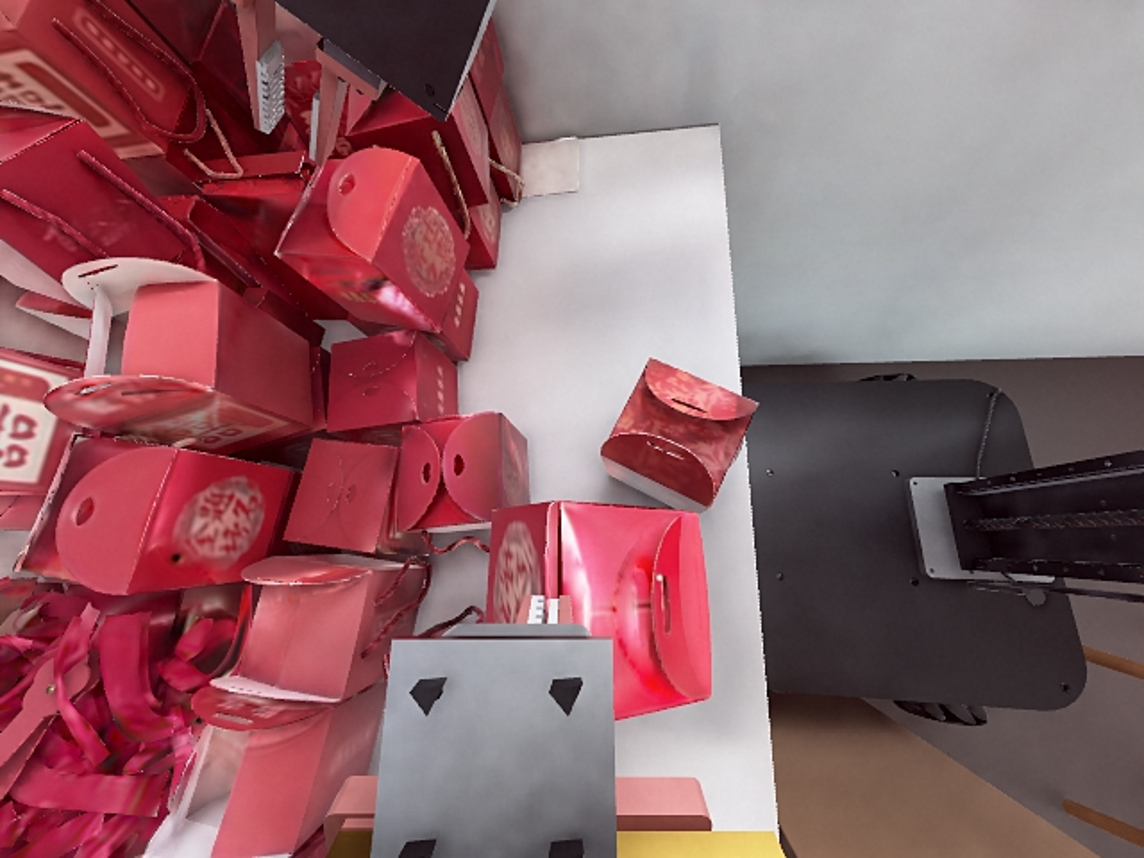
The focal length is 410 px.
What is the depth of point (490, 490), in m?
0.321
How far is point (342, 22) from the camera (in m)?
0.167
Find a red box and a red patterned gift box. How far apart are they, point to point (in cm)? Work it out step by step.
Red box: pixel (454, 481), depth ≈ 31.0 cm
Red patterned gift box: pixel (703, 435), depth ≈ 31.6 cm
Gap in the image plane ≈ 19.2 cm
Depth gap = 31.6 - 31.0 = 0.6 cm
Distance = √(gap in the image plane² + depth gap²) = √(19.2² + 0.6²) = 19.2 cm
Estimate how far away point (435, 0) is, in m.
0.155
